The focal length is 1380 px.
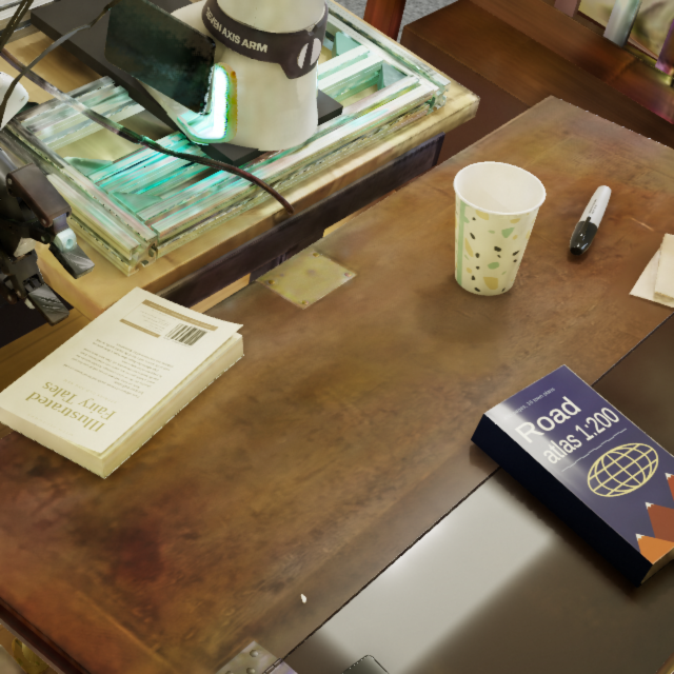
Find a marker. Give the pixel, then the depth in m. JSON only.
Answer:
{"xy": [603, 192], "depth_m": 1.508}

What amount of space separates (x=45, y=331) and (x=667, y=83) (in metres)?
1.102

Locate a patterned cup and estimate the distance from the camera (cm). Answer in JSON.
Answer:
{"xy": [482, 233], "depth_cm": 131.7}

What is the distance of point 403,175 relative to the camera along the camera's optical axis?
5.431 ft

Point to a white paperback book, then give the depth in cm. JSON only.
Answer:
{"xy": [183, 352], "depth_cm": 123.7}

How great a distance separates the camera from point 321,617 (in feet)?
3.448

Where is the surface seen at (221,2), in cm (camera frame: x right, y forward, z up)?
(-11.6, 139.2, 33.8)

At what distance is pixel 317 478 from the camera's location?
1165mm

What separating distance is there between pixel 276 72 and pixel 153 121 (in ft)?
0.649

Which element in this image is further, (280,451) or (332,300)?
(332,300)

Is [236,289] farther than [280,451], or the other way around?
[236,289]

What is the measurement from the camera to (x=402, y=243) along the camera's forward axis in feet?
4.707

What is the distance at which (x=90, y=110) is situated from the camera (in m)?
1.452

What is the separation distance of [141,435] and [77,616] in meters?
0.190

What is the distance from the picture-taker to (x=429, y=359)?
1293mm

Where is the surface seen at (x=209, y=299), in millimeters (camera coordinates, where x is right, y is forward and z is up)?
(-228, 2462, 67)

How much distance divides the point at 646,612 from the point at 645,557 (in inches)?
1.71

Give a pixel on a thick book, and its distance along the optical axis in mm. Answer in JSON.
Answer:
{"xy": [626, 517], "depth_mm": 1132}

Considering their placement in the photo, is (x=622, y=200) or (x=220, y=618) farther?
(x=622, y=200)

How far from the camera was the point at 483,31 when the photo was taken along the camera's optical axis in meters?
2.597

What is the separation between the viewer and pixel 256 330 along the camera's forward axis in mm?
1312
